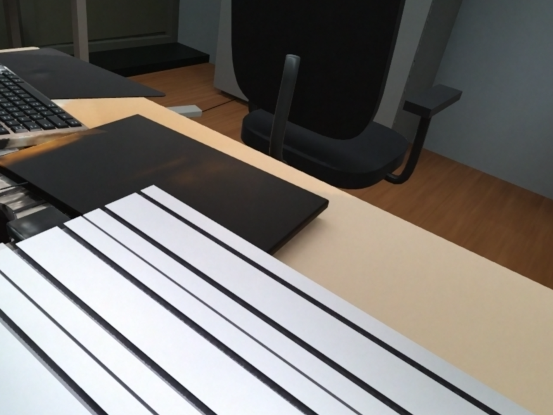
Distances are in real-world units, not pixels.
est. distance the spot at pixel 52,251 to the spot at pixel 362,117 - 93.0 centimetres
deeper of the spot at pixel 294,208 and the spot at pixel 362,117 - The spot at pixel 362,117
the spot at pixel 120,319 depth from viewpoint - 30.5 centimetres
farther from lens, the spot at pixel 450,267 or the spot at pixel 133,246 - The spot at pixel 450,267
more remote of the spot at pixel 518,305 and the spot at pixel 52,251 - The spot at pixel 518,305
